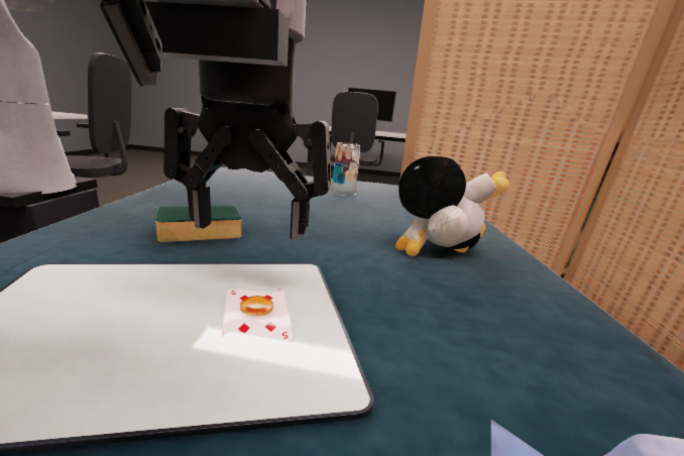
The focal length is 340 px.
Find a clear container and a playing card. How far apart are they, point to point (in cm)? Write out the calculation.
Clear container: at (343, 151), depth ≈ 75.5 cm
Playing card: at (276, 327), depth ≈ 28.8 cm
Gap across the image ≈ 30.8 cm
Depth gap = 75.5 − 28.8 = 46.7 cm
Total distance = √(gap across the image² + depth gap²) = √(30.8² + 46.7²) = 55.9 cm
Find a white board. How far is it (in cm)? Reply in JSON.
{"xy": [53, 353], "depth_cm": 23.9}
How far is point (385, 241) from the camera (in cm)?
53.0
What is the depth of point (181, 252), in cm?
42.7
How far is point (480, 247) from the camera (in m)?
0.541
